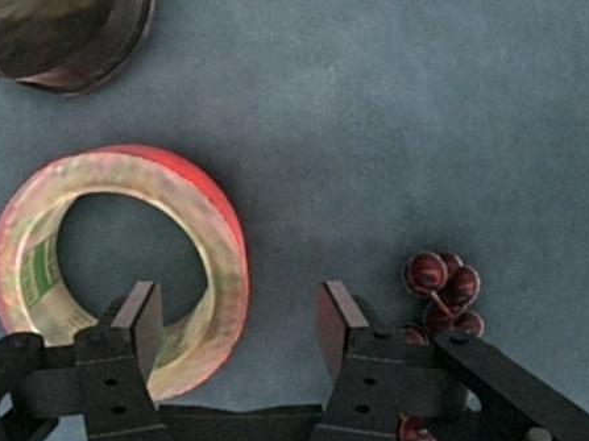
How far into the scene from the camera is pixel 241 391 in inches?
8.91

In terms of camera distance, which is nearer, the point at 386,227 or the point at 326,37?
the point at 326,37

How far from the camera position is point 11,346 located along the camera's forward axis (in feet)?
0.300

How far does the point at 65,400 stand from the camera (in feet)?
0.317

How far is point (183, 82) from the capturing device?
190 millimetres

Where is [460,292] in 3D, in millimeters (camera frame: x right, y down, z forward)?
(76, 33, 204)

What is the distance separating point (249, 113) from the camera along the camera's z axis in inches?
7.77

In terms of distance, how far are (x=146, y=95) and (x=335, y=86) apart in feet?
0.271

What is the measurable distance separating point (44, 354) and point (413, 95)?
18.1cm

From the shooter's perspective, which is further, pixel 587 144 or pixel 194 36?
pixel 587 144

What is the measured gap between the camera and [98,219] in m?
0.198

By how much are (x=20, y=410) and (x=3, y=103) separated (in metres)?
0.149

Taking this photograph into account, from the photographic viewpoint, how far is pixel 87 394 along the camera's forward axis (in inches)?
2.80

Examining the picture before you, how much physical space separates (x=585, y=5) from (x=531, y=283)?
157 mm

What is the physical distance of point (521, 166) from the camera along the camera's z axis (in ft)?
0.723

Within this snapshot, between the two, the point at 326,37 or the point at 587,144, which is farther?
the point at 587,144

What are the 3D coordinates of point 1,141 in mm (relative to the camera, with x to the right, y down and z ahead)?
(-134, -36, 184)

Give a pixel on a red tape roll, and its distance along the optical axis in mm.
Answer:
[203, 204], 161 mm
